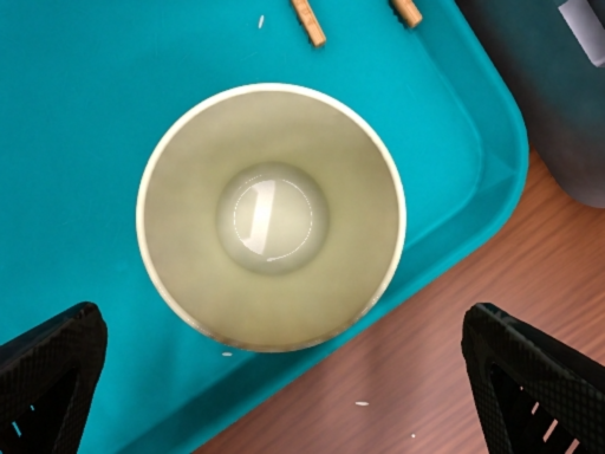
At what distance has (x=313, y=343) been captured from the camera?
0.381ft

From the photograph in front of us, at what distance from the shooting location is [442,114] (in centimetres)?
20.6

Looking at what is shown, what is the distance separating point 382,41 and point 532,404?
0.175 m

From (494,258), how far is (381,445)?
0.373ft

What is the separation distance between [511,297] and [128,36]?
231mm

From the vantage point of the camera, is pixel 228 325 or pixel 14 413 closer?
pixel 14 413

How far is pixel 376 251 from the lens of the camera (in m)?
0.130

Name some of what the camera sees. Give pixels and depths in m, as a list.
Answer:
- pale green cup [279,264]: 0.197 m
- wooden chopstick [409,18]: 0.196 m

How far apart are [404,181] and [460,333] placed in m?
0.085

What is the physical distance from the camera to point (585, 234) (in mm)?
220

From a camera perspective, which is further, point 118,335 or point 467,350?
point 118,335

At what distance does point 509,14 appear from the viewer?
179 millimetres

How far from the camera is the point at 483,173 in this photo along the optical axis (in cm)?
20.7

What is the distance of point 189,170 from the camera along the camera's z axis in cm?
13.8

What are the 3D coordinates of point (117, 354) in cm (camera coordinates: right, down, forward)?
(-8.8, 6.1, 19.7)

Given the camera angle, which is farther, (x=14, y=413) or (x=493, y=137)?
(x=493, y=137)

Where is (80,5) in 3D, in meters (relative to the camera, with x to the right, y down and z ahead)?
(-0.103, -0.103, 0.192)

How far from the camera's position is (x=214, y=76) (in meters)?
0.197
